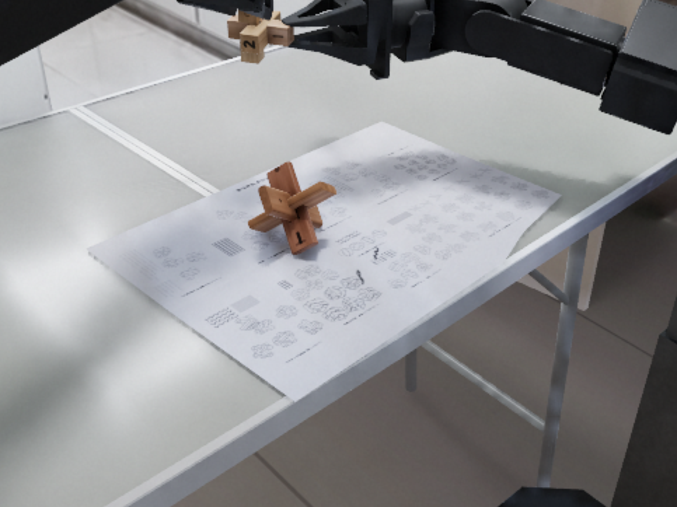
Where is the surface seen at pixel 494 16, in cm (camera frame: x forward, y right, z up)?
(82.1, 15.5, 23.7)

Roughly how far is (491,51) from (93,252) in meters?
0.44

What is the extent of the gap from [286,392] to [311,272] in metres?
0.16

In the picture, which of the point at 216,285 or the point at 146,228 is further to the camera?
the point at 146,228

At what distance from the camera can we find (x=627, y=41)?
0.78 meters

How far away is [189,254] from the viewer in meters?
0.81

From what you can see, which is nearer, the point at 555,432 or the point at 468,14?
the point at 468,14

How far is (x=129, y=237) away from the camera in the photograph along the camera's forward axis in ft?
2.72

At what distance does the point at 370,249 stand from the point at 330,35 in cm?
23.0

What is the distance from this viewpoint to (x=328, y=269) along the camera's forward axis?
78.4 cm

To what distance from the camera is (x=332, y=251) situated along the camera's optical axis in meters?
0.81

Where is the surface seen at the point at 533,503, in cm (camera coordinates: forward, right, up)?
(113.5, 27.1, -34.8)

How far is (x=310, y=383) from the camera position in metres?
0.66

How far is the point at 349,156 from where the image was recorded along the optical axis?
0.97 metres

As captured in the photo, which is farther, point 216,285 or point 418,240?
point 418,240

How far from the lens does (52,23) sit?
342mm

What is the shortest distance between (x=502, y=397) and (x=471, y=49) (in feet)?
2.46
